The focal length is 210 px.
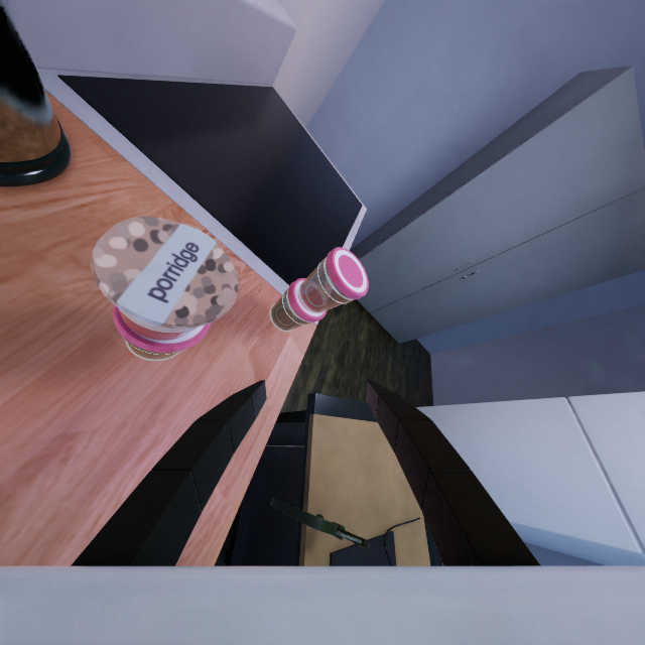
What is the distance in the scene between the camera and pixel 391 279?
6.452 feet

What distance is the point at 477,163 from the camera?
138.8cm

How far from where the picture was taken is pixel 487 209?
138.1 centimetres

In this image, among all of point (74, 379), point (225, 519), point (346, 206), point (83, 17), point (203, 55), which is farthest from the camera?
point (346, 206)

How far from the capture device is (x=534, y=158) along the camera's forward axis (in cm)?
116.1

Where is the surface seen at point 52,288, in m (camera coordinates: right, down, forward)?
(-0.297, -0.037, 0.228)

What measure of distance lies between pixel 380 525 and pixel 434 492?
706 mm

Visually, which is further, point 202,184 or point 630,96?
point 630,96

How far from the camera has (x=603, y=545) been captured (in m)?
0.992

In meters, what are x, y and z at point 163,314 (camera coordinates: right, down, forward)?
(-0.107, -0.005, 0.140)

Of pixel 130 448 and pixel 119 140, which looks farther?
pixel 119 140

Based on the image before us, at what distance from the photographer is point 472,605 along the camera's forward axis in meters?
0.045

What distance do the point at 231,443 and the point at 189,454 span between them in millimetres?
26

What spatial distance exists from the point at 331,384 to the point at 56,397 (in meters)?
1.549

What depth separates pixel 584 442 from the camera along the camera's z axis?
1.216 m

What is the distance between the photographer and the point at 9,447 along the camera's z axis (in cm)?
17.9

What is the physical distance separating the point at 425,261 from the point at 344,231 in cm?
130.6

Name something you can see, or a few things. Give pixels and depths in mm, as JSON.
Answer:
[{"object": "jar", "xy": [318, 294], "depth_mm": 310}]
